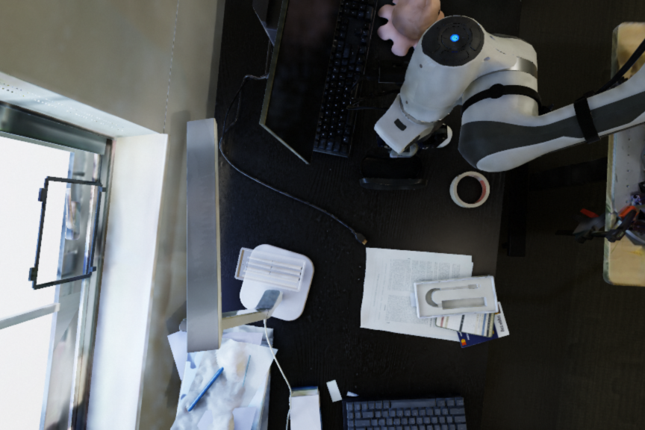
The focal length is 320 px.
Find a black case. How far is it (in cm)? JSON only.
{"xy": [397, 168], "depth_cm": 86.4}
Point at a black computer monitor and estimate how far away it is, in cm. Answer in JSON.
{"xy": [294, 117], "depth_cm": 59.5}
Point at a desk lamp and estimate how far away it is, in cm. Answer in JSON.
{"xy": [282, 301], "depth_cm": 86.6}
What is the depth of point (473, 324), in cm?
84.9
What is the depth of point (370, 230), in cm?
87.0
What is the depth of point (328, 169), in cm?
87.4
